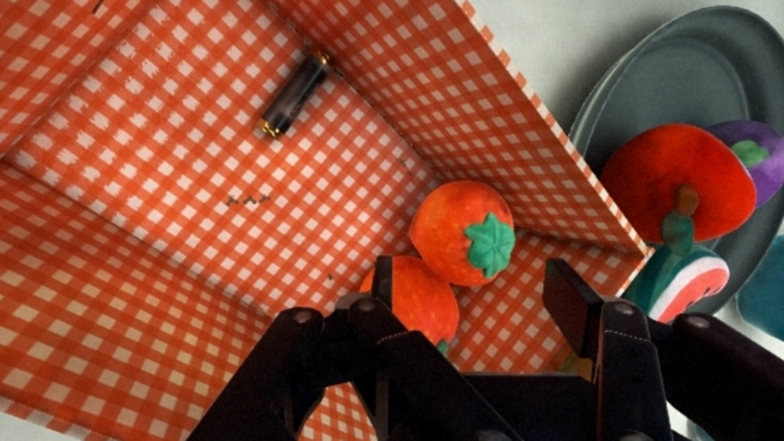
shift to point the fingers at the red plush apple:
Right 0.136 meters / up 0.026 meters
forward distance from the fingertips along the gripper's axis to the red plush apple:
0.073 meters
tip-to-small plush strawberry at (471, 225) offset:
Right 0.006 meters / up 0.012 meters / forward 0.024 meters
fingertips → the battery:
0.118 meters
